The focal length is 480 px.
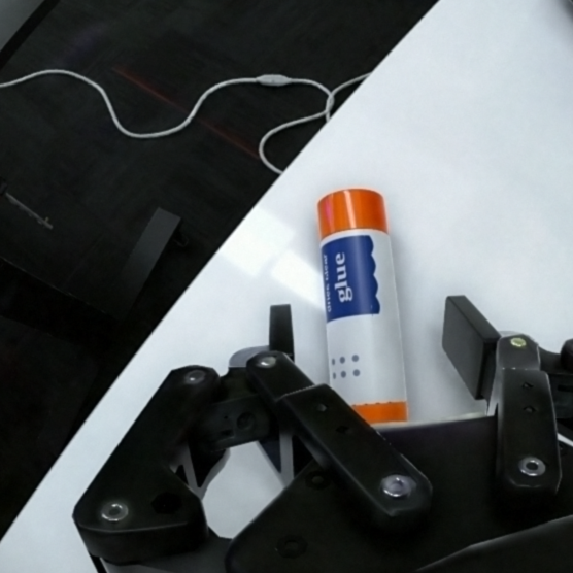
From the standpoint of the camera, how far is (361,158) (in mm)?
209

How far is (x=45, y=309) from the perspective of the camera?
715 millimetres

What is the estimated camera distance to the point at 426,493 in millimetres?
71

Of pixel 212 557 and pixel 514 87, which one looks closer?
pixel 212 557

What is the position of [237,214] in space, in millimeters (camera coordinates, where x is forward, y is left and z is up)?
(1140, 117, 171)

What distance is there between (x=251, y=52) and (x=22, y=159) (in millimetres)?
736

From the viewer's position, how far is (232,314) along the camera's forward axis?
19.3cm

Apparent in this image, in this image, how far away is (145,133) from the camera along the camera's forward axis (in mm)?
1214

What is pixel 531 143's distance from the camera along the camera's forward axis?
209 millimetres

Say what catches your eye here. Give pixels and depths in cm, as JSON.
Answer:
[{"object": "glue stick", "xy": [369, 370], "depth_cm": 15.8}]

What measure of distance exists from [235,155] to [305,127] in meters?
0.196

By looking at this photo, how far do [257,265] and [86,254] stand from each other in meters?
1.055

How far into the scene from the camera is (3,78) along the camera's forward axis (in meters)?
1.310

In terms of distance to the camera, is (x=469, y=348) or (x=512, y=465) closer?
(x=512, y=465)

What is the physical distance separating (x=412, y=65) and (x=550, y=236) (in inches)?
4.32

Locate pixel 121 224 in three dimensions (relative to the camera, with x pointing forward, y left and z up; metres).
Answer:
(1.147, 0.413, 0.155)

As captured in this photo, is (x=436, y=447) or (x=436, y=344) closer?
(x=436, y=447)

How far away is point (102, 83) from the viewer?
1270 millimetres
